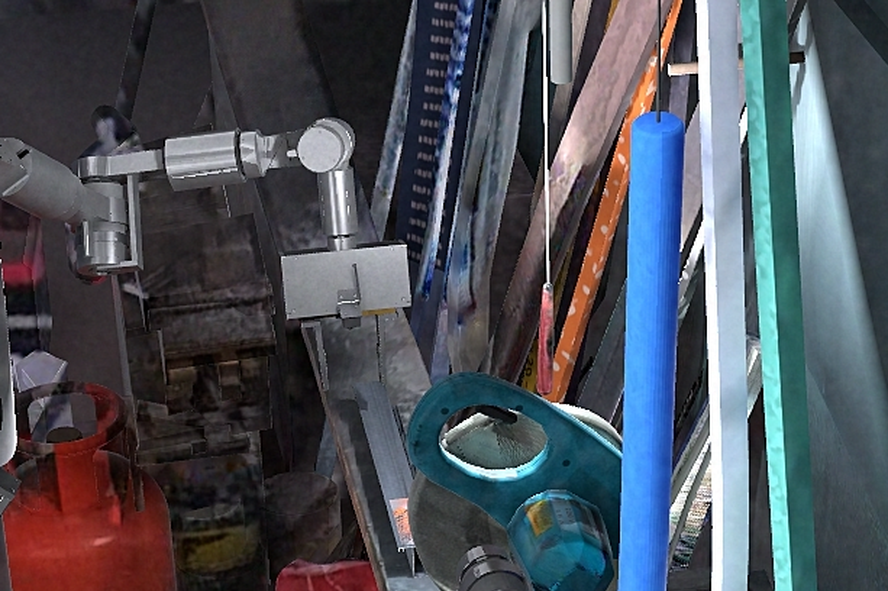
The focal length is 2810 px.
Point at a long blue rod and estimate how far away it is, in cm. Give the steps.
Pixel: (645, 196)
Endpoints: (623, 439), (673, 441)
Apparent size = sqrt((673 - 623)^2 + (441 - 439)^2) = 50 px
Real size ≈ 4.5 cm
Distance from the camera = focal length * real size / apparent size = 2810 * 4.5 / 50 = 252.9 cm
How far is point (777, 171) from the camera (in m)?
2.42
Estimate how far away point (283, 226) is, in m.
4.41
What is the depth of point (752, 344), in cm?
356.0
